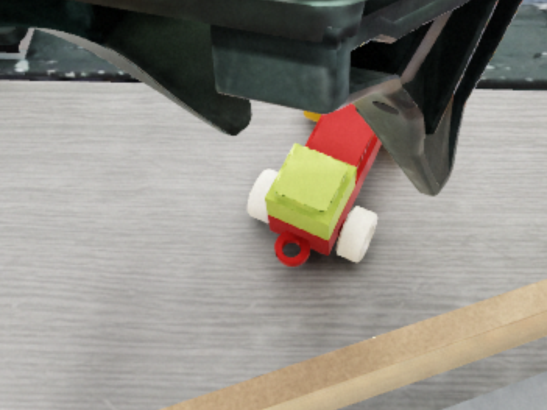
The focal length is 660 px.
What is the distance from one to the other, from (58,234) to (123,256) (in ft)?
0.12

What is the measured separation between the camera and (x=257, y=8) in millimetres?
89

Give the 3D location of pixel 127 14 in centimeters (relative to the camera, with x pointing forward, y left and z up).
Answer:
(18.2, 4.1, 5.3)

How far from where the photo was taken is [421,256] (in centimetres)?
33.4

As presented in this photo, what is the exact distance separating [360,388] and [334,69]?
170 mm

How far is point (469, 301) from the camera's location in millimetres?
323

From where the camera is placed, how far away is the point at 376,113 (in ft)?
0.47

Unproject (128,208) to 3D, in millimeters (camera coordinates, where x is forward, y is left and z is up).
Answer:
(356, 76, -1)

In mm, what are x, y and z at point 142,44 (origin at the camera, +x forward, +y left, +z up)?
(189, 38, 47)

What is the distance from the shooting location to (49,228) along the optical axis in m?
0.35

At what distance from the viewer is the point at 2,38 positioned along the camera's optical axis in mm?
385

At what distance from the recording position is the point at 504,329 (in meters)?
0.22

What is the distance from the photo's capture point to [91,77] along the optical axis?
39.2 cm

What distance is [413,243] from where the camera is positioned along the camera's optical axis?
33.7 centimetres
